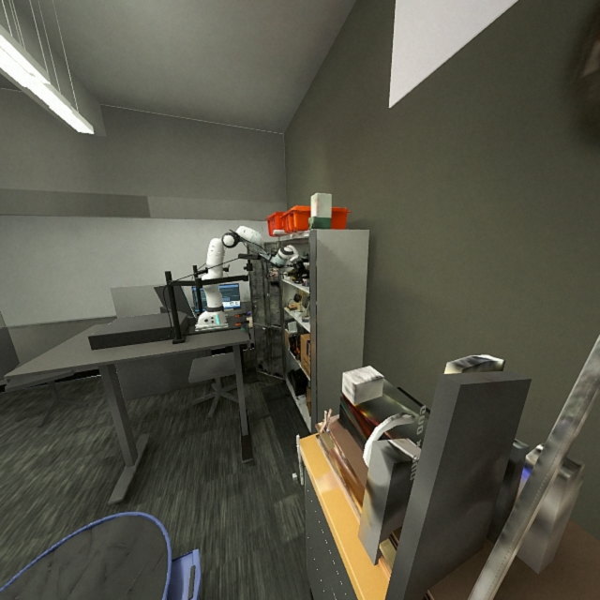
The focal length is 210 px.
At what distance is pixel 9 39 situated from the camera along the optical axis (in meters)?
0.921

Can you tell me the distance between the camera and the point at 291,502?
144.9 centimetres

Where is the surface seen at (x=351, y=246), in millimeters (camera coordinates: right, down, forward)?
(351, -371, 1456)

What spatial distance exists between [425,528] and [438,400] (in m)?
0.231

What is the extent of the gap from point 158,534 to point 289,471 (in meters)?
0.981

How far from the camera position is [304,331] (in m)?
2.092

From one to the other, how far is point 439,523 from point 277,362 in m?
2.211

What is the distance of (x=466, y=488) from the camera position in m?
0.381

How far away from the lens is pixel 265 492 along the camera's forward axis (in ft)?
4.949

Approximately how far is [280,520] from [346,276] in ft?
5.400

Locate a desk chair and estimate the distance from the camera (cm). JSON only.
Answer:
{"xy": [207, 369], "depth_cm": 216.9}

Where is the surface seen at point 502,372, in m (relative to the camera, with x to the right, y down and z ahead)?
(0.369, 0.133, 0.386)

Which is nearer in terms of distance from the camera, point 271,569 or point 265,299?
point 271,569

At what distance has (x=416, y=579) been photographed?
39.0 centimetres

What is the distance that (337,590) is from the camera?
2.133ft

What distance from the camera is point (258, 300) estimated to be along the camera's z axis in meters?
2.434

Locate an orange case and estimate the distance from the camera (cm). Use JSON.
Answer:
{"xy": [291, 218], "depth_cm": 153.6}

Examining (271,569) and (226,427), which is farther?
(226,427)

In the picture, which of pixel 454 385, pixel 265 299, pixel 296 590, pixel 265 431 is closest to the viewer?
pixel 454 385
